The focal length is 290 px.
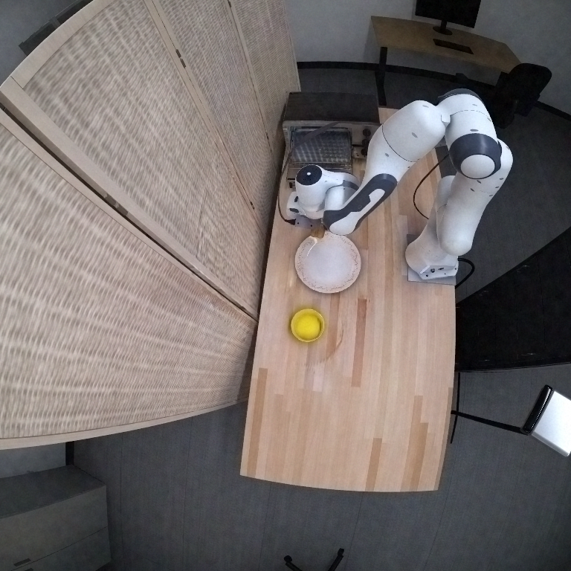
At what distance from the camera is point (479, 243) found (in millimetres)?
1801

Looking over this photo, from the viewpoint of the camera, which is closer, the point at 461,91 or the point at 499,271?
the point at 461,91

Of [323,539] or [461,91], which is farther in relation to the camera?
[323,539]

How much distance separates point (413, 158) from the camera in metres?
0.507

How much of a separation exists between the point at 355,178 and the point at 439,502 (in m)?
2.016

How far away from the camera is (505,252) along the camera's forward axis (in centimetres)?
174.6

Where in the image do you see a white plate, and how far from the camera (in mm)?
(326,271), 1094 mm

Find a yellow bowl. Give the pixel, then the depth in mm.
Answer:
[308, 321], 1049 mm

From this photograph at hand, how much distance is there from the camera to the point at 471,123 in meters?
0.383

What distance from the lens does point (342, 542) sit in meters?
1.347

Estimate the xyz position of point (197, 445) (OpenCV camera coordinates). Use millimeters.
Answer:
(-603, 1096, 1689)

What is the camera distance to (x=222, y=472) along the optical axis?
5.289 feet

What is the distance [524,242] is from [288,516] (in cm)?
268.8

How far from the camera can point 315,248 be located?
1.128 metres

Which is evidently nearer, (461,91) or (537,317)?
(461,91)

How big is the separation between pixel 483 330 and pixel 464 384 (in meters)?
0.713

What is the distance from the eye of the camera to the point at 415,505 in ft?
4.446

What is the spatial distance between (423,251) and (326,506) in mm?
1650

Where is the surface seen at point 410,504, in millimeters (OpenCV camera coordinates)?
(820, 1433, 1366)
